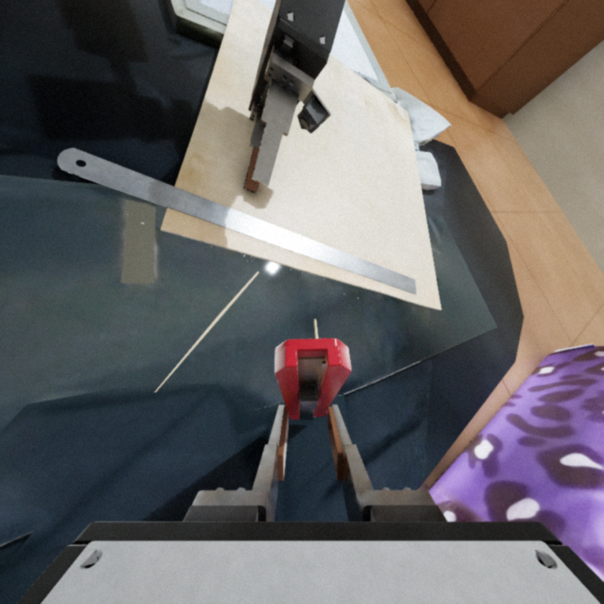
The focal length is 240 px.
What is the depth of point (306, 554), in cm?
6.7
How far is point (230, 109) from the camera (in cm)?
31.9
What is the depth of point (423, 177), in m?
0.524
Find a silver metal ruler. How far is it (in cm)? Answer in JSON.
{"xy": [248, 225], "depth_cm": 27.9}
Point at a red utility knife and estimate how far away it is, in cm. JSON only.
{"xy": [310, 370], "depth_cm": 10.4}
